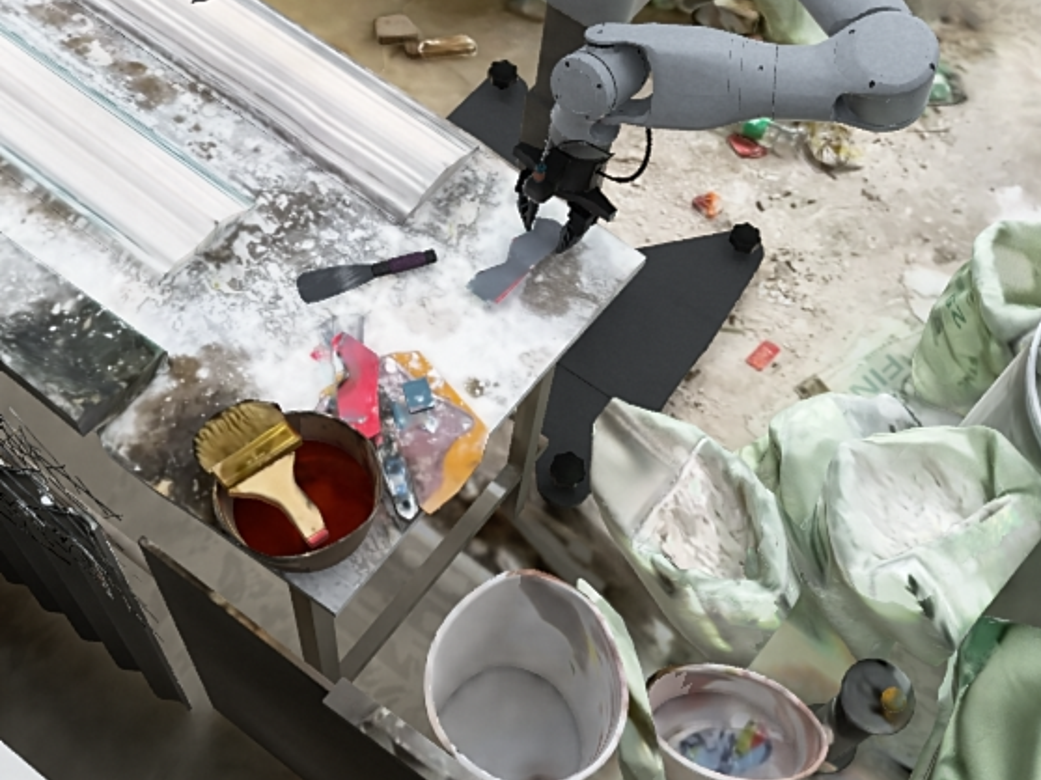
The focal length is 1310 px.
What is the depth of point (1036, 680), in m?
1.894
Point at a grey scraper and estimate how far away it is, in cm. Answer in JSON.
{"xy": [528, 243], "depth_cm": 164.6}
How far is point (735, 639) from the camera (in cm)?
191.8
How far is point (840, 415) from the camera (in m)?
2.288
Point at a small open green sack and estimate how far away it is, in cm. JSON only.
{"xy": [698, 564], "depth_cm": 192.3}
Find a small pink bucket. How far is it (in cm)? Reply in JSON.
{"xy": [752, 758], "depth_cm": 198.0}
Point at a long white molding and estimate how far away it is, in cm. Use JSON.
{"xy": [181, 209], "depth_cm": 159.8}
